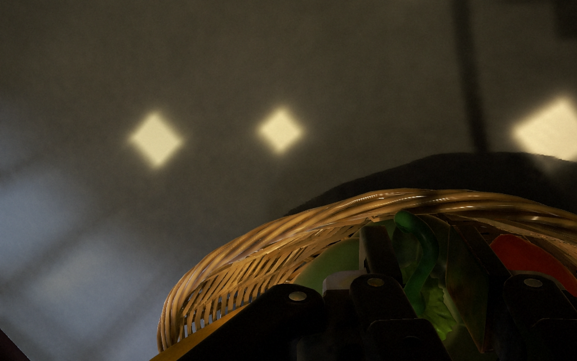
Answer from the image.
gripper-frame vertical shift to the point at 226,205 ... down by 2.3 cm
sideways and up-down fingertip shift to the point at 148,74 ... left by 11.1 cm, up by 4.4 cm
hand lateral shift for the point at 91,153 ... left by 15.6 cm
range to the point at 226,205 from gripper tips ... 13.3 cm
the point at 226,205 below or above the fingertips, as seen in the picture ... above
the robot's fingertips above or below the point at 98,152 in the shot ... below
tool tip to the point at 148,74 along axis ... 10.7 cm
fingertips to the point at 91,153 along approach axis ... 13.6 cm
